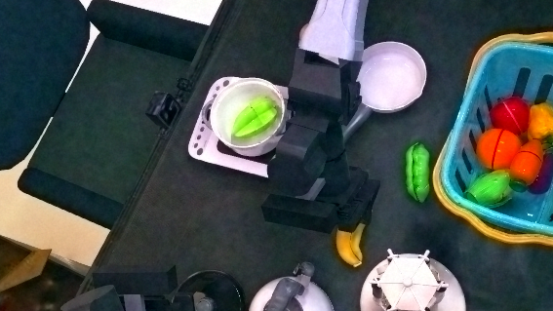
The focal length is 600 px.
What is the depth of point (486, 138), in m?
0.830
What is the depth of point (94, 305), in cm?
58.9
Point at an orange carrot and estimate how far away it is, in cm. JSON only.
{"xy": [524, 167], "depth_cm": 78.5}
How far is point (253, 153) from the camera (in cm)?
91.0
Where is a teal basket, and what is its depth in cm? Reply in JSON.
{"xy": [528, 216], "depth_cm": 83.0}
